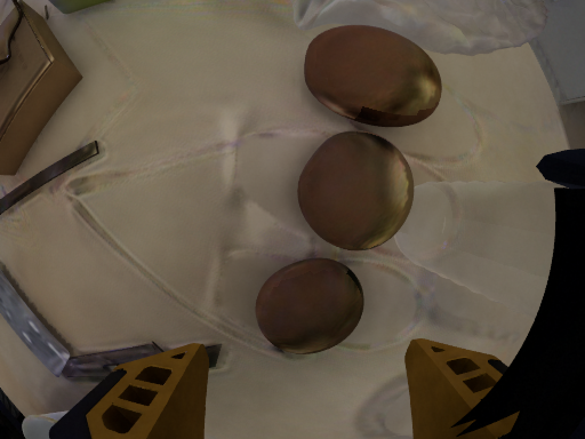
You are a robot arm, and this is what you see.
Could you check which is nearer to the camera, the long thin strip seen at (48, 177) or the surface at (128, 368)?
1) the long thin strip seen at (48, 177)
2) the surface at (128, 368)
2

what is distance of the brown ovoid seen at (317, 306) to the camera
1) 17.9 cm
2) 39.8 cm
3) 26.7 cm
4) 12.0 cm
4

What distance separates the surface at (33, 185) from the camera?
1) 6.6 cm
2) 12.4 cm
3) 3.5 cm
2

